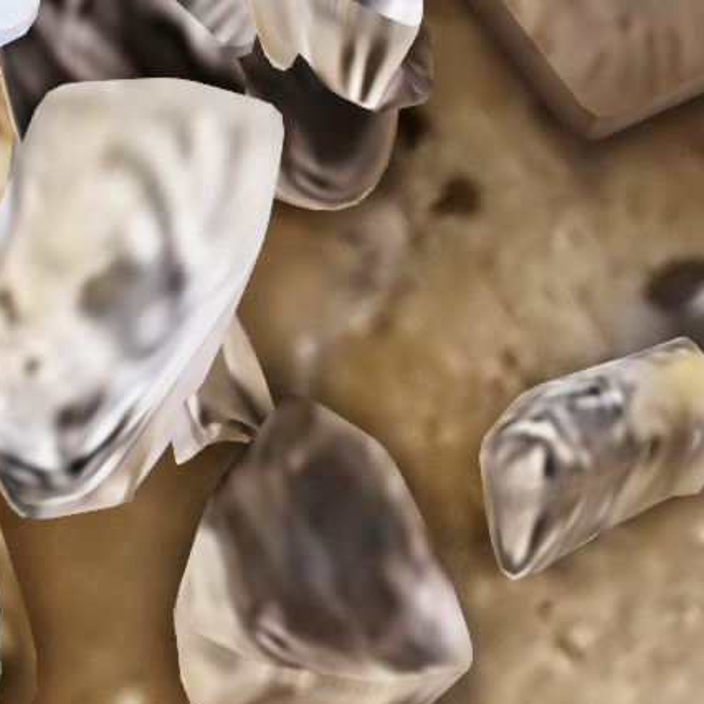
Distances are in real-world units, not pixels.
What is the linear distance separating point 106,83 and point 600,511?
0.309ft

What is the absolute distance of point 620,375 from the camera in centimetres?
23.2

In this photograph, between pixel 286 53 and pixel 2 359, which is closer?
pixel 2 359

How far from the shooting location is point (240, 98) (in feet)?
0.588

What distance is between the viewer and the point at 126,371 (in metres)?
0.181

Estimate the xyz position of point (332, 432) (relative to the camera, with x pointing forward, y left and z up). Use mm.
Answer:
(231, 3, -11)

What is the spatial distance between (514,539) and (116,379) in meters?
0.069

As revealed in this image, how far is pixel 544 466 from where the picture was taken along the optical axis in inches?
8.69

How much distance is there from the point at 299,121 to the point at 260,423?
0.048 meters

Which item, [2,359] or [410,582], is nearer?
[2,359]

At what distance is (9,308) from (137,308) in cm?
1.4

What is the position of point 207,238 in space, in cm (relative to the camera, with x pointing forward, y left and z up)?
(18.0, 1.5, 1.2)

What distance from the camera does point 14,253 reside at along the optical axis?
0.186 m

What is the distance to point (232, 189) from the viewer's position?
18.0cm

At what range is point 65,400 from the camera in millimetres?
182

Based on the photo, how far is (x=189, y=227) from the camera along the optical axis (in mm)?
182

